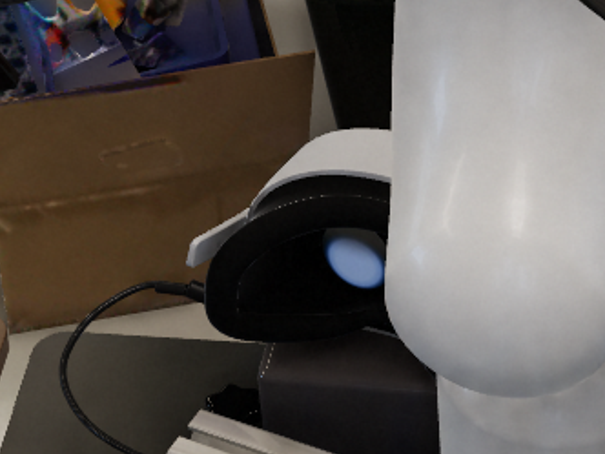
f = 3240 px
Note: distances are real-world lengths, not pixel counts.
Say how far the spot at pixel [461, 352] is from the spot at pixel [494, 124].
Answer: About 0.09 meters
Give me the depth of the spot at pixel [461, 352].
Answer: About 1.26 meters
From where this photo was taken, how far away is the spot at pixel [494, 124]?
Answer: About 1.24 meters
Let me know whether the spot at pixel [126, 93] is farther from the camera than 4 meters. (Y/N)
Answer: N
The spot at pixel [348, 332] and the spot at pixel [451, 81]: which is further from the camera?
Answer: The spot at pixel [348, 332]
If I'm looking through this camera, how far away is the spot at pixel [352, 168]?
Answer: About 1.71 meters
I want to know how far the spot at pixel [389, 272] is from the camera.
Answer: About 1.27 meters
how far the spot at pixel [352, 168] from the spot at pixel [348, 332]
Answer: About 0.09 meters
